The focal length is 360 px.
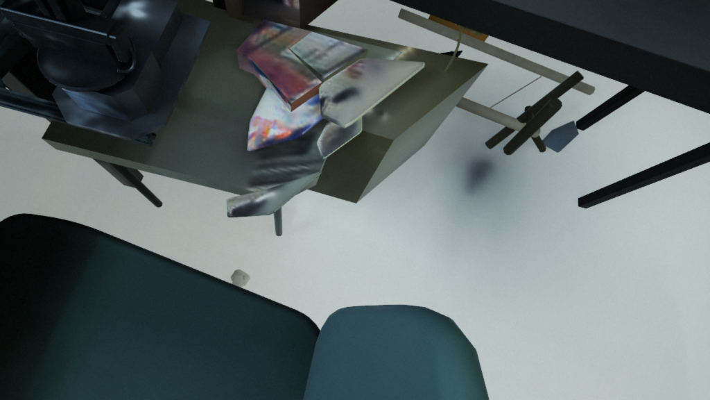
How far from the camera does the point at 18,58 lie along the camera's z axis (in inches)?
21.55

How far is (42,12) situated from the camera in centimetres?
37.4

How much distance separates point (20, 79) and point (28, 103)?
0.284 m

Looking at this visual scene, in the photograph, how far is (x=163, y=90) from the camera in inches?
20.49

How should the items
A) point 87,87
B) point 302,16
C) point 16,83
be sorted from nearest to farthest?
point 87,87
point 16,83
point 302,16

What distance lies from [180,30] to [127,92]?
0.546 feet

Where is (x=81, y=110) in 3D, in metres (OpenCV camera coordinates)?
(-0.373, -0.122, 0.490)

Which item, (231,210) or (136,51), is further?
(231,210)

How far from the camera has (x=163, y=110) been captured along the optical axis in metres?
0.511

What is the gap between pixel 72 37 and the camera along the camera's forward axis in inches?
15.59

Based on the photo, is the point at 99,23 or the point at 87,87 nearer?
the point at 99,23

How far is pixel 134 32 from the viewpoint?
50.7cm

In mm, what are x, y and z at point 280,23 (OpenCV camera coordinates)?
(-185, -437, 891)

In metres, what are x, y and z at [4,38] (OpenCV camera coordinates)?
(-0.518, -0.238, 0.531)

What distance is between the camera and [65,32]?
0.393 meters

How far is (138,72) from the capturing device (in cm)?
45.8

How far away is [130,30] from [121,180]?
830mm

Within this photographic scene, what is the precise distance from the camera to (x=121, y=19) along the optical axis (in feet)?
1.671

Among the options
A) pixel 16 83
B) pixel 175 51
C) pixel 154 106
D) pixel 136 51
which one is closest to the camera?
pixel 136 51

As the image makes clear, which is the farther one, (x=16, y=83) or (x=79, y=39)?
(x=16, y=83)

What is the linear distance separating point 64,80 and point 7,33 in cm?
23.7

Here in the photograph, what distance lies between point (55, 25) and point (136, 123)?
13.9cm

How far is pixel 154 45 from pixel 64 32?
0.404ft
